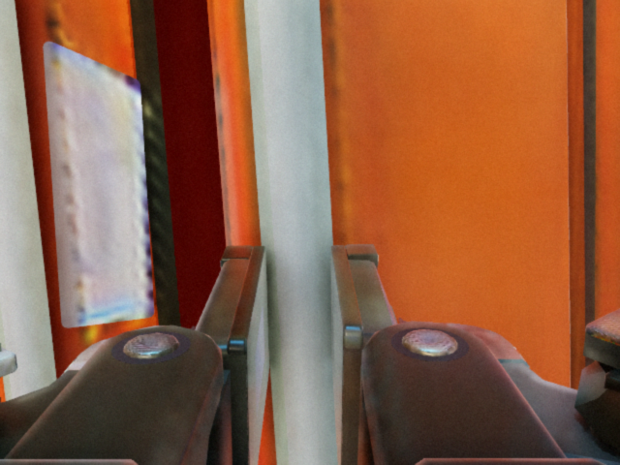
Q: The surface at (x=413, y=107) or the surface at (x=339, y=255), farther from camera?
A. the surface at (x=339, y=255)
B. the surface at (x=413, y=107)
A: B
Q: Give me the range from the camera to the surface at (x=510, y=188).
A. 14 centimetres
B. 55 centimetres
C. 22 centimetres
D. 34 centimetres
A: A
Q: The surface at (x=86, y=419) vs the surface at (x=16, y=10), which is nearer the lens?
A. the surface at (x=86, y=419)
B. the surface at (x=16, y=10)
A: A
